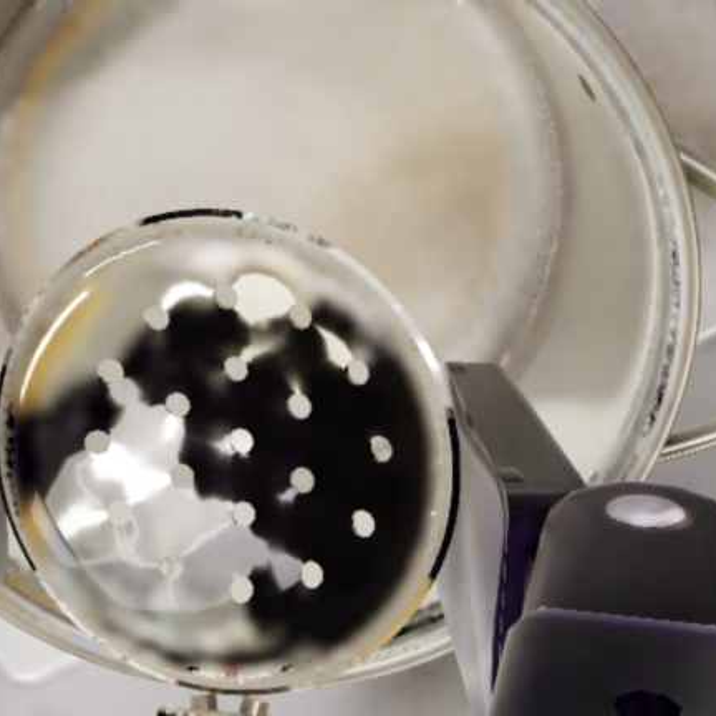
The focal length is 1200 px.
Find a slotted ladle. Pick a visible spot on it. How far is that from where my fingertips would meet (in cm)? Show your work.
Where the fingertips would meet: pixel (221, 448), depth ≈ 12.1 cm
Slotted ladle: pixel (40, 451), depth ≈ 11.6 cm
Forward = object depth - fingertip depth = 11.6 - 12.1 = -0.5 cm
Right of the fingertips ≈ -1.7 cm
Down from the fingertips ≈ 0.0 cm
Straight-line distance = sqrt(forward^2 + right^2 + down^2) = sqrt((-0.5)^2 + (-1.7)^2 + 0.0^2) = 1.8 cm
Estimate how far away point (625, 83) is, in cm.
15.8
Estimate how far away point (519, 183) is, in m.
0.227
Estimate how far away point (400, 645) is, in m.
0.202
